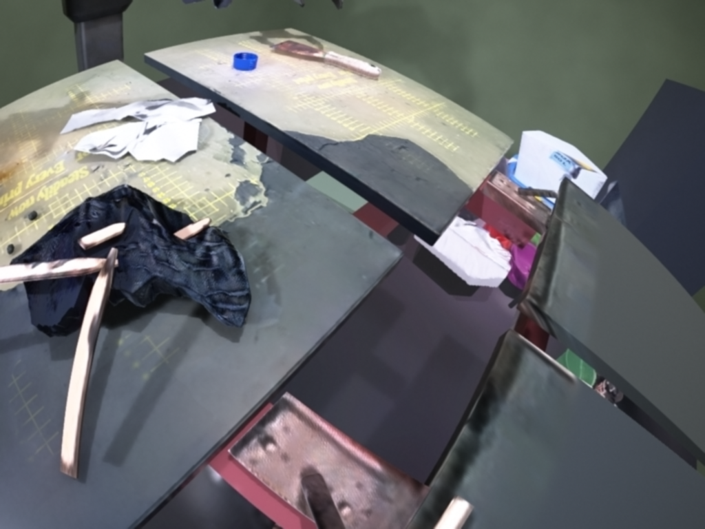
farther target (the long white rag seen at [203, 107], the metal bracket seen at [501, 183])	The metal bracket.
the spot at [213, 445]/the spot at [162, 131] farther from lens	The spot at [162, 131].
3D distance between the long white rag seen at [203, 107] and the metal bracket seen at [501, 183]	41.1cm.
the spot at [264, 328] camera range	21.3cm.
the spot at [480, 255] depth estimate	122.7cm.
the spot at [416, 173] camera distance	37.9cm.
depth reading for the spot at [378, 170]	36.0cm.
